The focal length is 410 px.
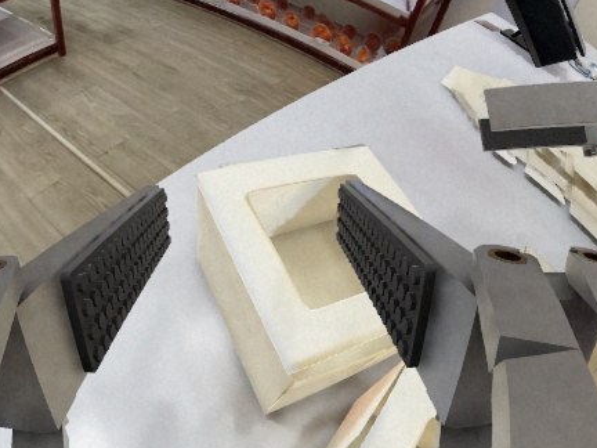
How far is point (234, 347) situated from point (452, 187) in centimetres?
30.9

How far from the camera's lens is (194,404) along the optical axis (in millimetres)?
234

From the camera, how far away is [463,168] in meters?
0.47

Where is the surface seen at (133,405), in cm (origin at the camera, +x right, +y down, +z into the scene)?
(-10.4, 11.3, 22.3)

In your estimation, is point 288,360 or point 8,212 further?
point 8,212

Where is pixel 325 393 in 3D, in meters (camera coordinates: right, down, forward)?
(0.020, 0.115, 0.260)

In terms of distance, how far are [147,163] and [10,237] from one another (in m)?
0.60

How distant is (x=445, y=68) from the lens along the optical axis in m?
0.67

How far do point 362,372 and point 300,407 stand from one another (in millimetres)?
54

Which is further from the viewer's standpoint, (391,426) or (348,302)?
(348,302)

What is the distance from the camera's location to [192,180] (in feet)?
1.16

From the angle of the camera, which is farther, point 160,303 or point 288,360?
point 160,303

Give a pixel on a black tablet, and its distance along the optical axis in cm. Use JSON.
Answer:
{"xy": [546, 33], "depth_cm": 87.3}

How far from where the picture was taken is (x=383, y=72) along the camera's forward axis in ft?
1.91

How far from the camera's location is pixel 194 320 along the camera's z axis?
272 millimetres

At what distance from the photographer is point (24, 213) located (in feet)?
4.10

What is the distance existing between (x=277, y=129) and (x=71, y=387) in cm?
39.4

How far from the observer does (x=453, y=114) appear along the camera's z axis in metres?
0.56
